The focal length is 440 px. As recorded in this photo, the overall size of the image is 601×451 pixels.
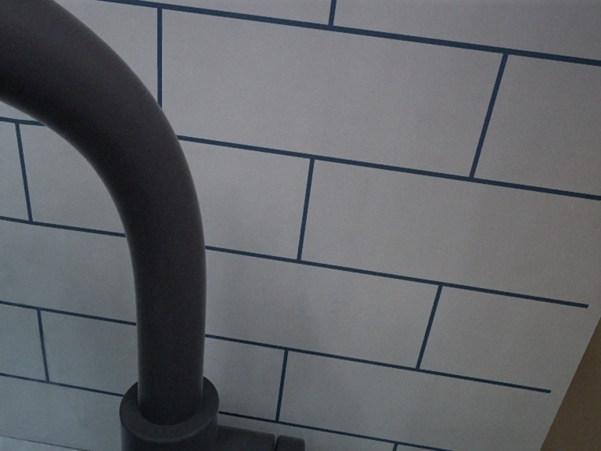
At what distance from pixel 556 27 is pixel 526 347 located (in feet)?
0.344

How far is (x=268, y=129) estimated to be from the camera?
0.449 feet

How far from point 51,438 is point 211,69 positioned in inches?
7.04

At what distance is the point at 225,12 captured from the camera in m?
0.125

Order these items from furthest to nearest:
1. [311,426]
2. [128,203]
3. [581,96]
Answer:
1. [311,426]
2. [581,96]
3. [128,203]

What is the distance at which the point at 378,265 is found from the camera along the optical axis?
0.494 ft

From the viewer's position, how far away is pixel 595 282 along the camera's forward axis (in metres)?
0.145

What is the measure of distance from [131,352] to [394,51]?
0.480 ft

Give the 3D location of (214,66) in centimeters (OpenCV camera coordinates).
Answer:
(-2.6, -4.8, 13.1)

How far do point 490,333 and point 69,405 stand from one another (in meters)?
0.175

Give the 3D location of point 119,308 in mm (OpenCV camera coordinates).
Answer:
(-69, 32, 168)

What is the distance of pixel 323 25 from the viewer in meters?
0.124

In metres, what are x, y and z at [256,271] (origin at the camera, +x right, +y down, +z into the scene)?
(-0.016, 0.016, 0.156)

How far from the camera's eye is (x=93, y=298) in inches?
6.58

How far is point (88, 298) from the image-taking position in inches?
6.59

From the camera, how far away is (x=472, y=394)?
0.167 meters

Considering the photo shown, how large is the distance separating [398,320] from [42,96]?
0.418 ft

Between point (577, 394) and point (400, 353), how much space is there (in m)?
0.063

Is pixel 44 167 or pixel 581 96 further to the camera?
pixel 44 167

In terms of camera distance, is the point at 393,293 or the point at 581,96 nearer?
the point at 581,96

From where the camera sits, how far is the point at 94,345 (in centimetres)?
17.6

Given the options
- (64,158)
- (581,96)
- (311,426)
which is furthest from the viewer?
(311,426)

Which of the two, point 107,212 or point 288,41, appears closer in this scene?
point 288,41
